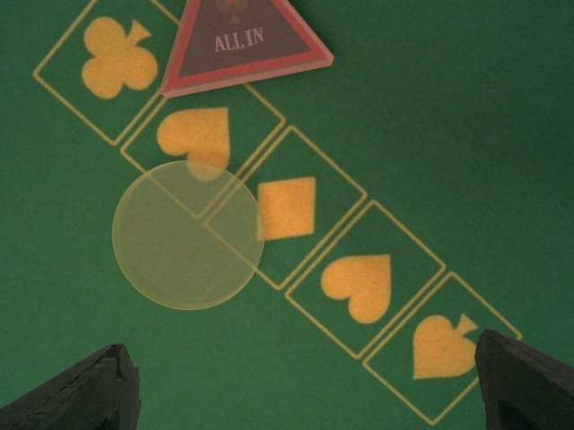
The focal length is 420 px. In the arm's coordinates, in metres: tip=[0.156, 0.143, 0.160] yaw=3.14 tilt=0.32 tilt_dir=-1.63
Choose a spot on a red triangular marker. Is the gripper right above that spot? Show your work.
Red triangular marker: pixel (276, 47)
Spot straight below the gripper: (298, 272)
Offset right in the picture ≈ -0.006 m
Offset up in the picture ≈ 0.089 m
Picture right, in the arm's axes = (cos(yaw), sin(yaw)) = (cos(3.14), sin(3.14)) = (-1.000, 0.002)
Picture up, in the arm's axes = (-sin(yaw), cos(yaw)) = (-0.002, -1.000)
Move = offset right × picture right + offset up × picture up = -0.006 × (-1.000, 0.002) + 0.089 × (-0.002, -1.000) = (0.006, -0.089) m
Target = tip + move = (0.156, 0.143) + (0.006, -0.089) = (0.162, 0.054) m
Length of the move = √(0.006² + (-0.089)²) = 0.089 m
Lined up (within 0.02 m)? 0.089 ≥ 0.02, so no
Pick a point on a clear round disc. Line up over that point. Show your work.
Clear round disc: pixel (176, 242)
Spot straight below the gripper: (298, 272)
Offset right in the picture ≈ -0.048 m
Offset up in the picture ≈ 0.016 m
Picture right, in the arm's axes = (cos(yaw), sin(yaw)) = (cos(3.14), sin(3.14)) = (-1.000, 0.002)
Picture up, in the arm's axes = (-sin(yaw), cos(yaw)) = (-0.002, -1.000)
Move = offset right × picture right + offset up × picture up = -0.048 × (-1.000, 0.002) + 0.016 × (-0.002, -1.000) = (0.048, -0.016) m
Target = tip + move = (0.156, 0.143) + (0.048, -0.016) = (0.204, 0.127) m
Length of the move = √(0.048² + (-0.016)²) = 0.051 m
Lined up to begin with (within 0.02 m)? 0.051 ≥ 0.02, so no
